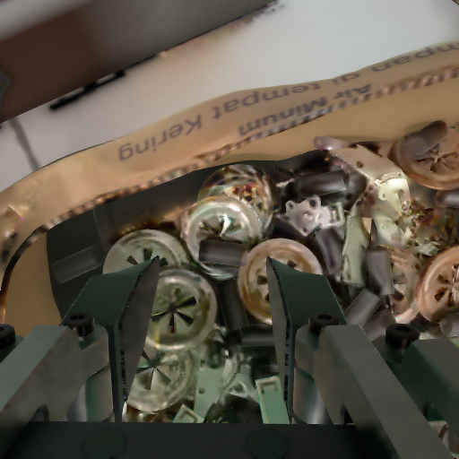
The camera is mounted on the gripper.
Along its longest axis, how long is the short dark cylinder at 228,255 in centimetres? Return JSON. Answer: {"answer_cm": 2.1}
